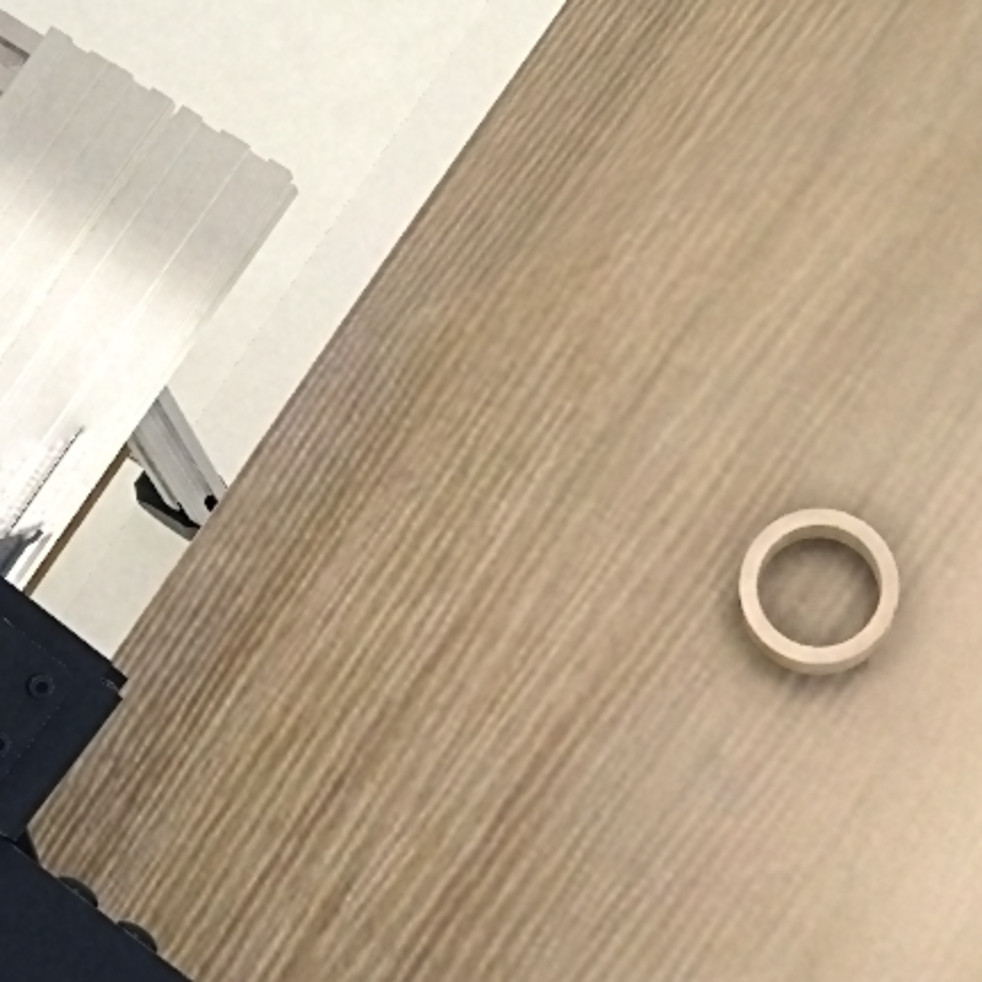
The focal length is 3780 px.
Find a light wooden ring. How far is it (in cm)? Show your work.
Pixel: (887, 569)
Edges: (819, 509), (819, 675)
Size in the image = 675 - 509 = 166 px
Physical size: about 4.3 cm
Distance from the camera = focal length * physical size / size in the image = 3780 * 4.3 / 166 = 97.9 cm
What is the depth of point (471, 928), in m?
0.965
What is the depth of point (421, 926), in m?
0.965
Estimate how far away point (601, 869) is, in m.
0.967
